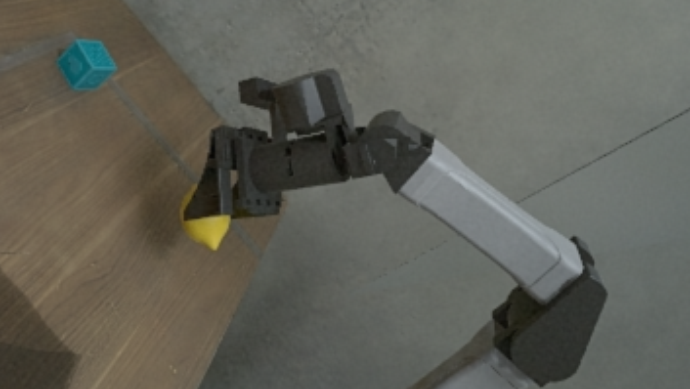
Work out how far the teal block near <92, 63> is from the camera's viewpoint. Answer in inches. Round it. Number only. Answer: 32
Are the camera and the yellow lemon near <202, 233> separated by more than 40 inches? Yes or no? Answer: no
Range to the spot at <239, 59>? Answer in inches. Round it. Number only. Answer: 43
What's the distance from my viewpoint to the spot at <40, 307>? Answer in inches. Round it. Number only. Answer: 24
